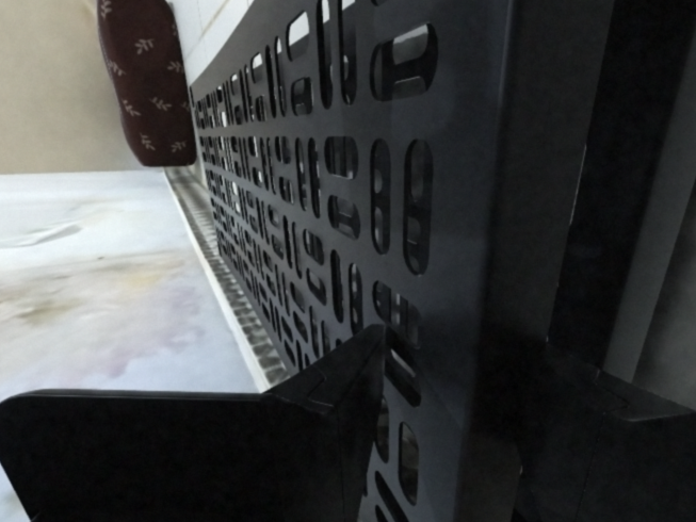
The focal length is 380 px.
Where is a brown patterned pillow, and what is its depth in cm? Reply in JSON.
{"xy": [146, 112], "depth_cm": 111.6}
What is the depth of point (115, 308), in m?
0.432
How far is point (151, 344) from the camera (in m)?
0.361
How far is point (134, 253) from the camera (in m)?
0.623
